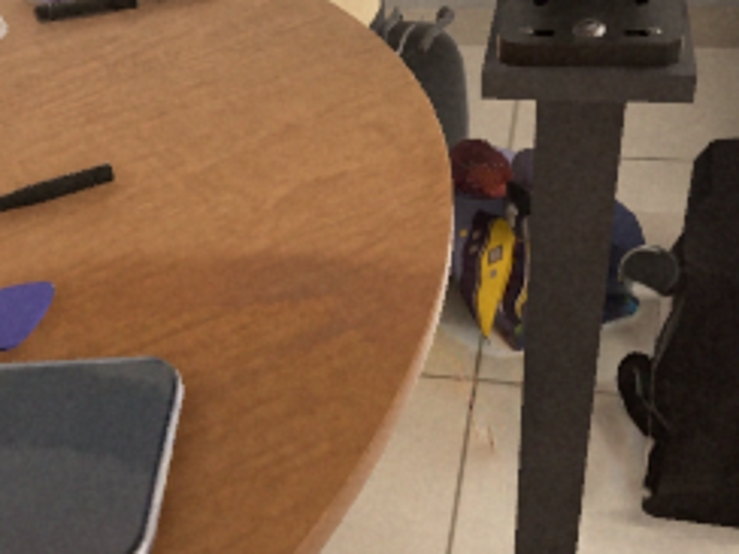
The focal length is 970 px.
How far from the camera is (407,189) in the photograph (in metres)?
0.333

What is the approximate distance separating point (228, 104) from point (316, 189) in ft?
0.259

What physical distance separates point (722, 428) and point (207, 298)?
0.931m

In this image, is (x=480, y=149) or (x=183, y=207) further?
(x=480, y=149)

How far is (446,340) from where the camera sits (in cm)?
143.2

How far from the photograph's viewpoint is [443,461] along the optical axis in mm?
1250

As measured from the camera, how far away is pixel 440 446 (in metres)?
1.271

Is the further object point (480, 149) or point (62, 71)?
point (480, 149)

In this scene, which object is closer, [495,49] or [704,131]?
[495,49]

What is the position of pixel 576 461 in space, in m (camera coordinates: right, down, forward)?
(0.131, 0.118, 0.635)

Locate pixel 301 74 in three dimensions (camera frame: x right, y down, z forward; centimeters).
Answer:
(-2.9, -8.6, 41.0)

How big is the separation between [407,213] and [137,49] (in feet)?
0.625

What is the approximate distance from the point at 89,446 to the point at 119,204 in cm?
12.5

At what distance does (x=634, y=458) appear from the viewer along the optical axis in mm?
1242

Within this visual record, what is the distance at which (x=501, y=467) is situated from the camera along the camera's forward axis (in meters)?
1.239

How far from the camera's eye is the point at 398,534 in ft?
3.819

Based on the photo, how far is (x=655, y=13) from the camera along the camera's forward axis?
398mm
